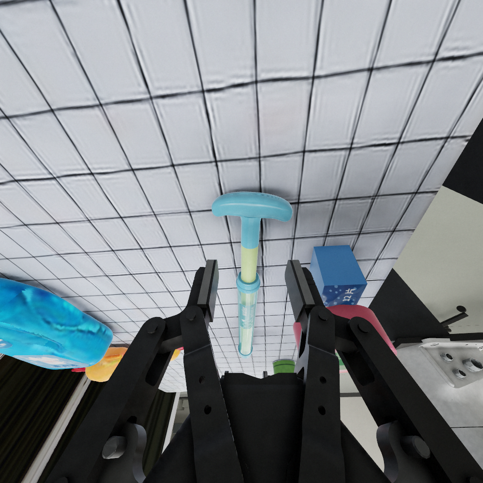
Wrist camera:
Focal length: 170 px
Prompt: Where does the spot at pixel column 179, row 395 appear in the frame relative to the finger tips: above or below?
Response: below

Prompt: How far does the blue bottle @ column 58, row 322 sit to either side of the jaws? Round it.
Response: left 30 cm

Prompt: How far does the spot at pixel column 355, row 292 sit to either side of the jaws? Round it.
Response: right 12 cm

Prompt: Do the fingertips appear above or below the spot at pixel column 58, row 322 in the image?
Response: above

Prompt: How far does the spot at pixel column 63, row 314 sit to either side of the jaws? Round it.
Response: left 30 cm

